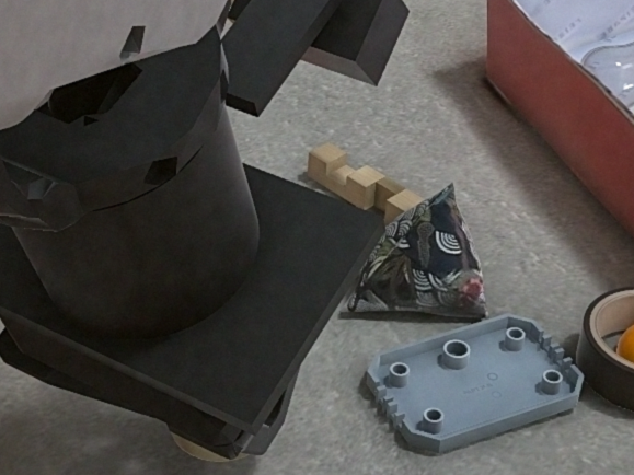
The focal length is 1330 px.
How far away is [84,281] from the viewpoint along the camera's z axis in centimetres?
30.4

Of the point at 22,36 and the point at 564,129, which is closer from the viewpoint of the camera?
the point at 22,36

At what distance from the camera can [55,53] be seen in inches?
7.62

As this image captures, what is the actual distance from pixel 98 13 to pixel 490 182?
372mm

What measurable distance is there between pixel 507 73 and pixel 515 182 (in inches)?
2.60

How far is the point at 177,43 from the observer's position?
23.2cm

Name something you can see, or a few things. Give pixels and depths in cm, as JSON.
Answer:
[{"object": "black patterned fabric pouch", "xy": [436, 271], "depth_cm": 47.1}, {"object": "tape roll", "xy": [613, 372], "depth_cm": 44.5}, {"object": "grey plastic plate", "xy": [469, 361], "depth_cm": 46.4}]

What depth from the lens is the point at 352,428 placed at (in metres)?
0.441

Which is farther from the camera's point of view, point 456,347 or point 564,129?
point 564,129

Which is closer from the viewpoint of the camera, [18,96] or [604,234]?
[18,96]

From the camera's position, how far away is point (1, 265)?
1.124 ft

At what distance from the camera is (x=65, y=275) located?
30.5 centimetres

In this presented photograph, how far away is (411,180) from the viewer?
0.556m

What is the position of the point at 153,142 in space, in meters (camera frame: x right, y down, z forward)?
(-0.034, -0.020, 0.273)

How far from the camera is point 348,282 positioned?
1.083 feet

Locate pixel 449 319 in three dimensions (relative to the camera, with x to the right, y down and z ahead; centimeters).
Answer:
(4.9, 3.0, 48.6)

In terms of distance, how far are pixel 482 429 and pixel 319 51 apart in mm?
141

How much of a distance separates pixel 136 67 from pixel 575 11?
0.374m
